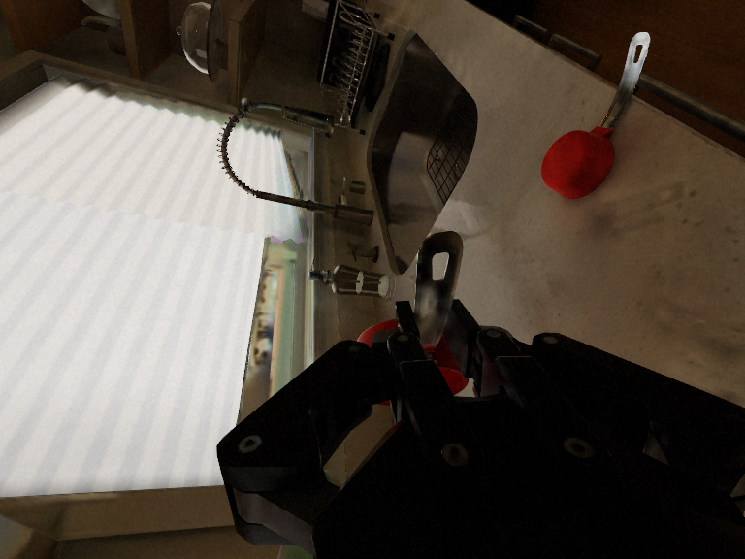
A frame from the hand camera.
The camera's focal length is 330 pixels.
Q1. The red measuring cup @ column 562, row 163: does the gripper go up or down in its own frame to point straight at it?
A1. Up.

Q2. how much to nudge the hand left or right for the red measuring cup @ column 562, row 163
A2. 16.1 cm right.

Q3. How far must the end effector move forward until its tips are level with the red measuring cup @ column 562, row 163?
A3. Roughly 18.1 cm.

